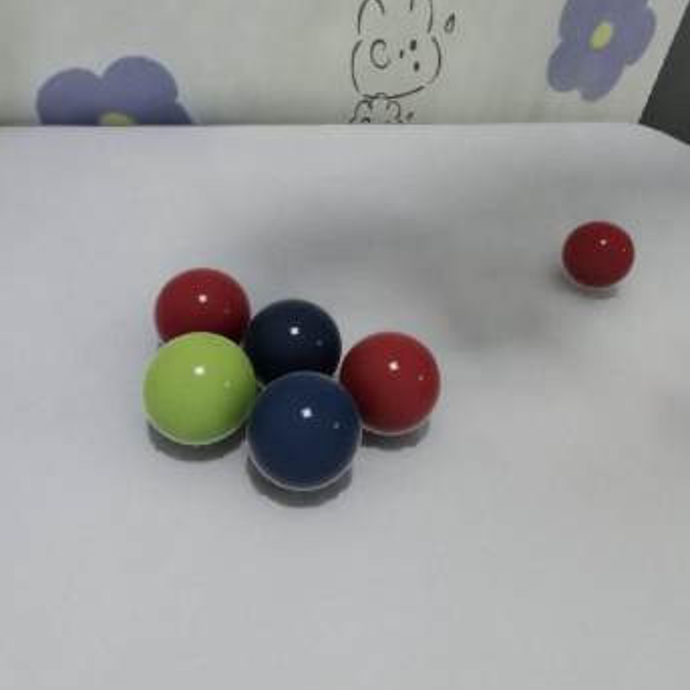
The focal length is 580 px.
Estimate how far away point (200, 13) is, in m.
0.402
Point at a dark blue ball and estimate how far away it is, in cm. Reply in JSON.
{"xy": [294, 433], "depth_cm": 16.3}
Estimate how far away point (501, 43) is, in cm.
51.3
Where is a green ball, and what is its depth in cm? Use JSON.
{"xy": [190, 383], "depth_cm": 17.1}
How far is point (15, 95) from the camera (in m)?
0.379
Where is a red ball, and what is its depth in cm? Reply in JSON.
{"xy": [604, 252], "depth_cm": 28.4}
